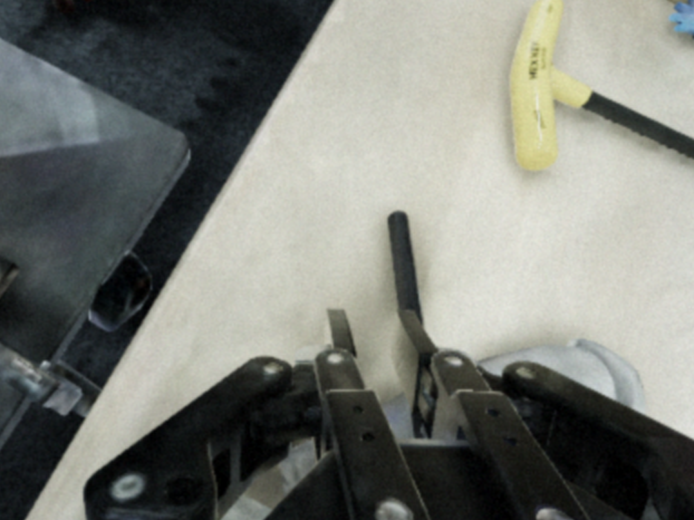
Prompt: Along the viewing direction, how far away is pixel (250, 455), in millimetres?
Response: 112 millimetres, roughly.

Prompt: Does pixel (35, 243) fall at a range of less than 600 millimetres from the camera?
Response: Yes.

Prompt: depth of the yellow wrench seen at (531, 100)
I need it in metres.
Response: I'd say 0.256 metres.

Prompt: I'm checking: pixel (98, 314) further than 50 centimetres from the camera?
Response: No.

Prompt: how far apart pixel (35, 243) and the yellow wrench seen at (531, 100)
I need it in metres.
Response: I get 0.321 metres.

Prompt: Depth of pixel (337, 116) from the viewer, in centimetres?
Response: Looks like 23.3 centimetres.

